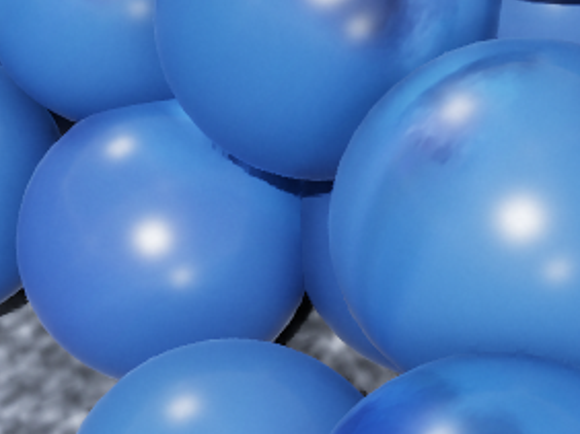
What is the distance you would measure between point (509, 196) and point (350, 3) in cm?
4.6

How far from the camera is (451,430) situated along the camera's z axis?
0.190 m

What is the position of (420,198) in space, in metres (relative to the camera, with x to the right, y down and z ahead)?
(0.020, -0.003, 0.210)

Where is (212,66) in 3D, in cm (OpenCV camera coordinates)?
(-1.3, -2.6, 23.9)

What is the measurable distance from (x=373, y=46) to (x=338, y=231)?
0.031m

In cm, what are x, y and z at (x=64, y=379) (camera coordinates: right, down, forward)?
(-5.1, 3.6, 30.5)

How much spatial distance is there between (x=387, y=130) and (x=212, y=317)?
2.60 inches

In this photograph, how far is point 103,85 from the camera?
0.910 feet

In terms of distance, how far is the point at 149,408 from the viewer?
229 millimetres

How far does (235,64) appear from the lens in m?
0.236

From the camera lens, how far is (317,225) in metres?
0.274

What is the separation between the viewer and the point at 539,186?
0.204 metres

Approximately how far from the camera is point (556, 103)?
210 millimetres

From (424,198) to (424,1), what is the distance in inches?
1.56

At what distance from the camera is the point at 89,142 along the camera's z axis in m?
0.275

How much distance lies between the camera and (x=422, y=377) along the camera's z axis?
204mm
